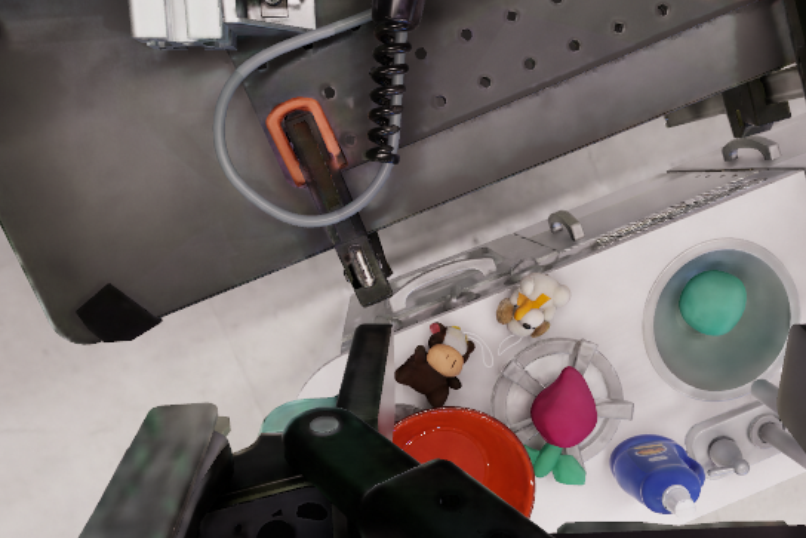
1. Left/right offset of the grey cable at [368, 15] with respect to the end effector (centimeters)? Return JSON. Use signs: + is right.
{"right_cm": -6.7}
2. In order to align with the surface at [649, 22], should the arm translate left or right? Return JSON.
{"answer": "right"}
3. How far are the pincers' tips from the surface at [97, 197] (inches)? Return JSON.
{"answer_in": 12.6}
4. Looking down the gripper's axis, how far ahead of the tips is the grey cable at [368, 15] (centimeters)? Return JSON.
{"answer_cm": 25.3}
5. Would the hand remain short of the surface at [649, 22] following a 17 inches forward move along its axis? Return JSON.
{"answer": false}
